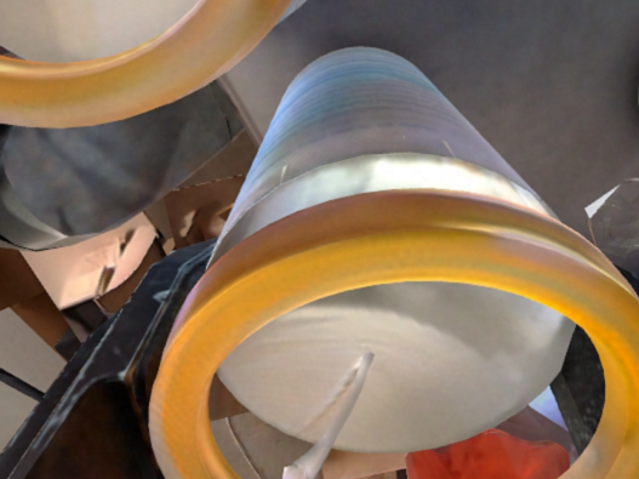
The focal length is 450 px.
> depth from camera for the candle jar located at (437, 370)
approx. 8.9 cm
> Please report how much more distance separates the camera from the spot at (123, 243) than from the spot at (292, 351).
approx. 48.3 cm
> How far back from the lens is the spot at (472, 288)?
approx. 7.8 cm
> Is the spot at (173, 148) farther from the camera than the spot at (509, 178)? Write 1 for yes and 0 for no.
1
> ok so the spot at (437, 106) and the spot at (120, 318), which one is further away from the camera in this shot
the spot at (437, 106)
> Estimate the real-world distance between the candle jar located at (437, 370) and the spot at (120, 318).
approx. 5.8 cm
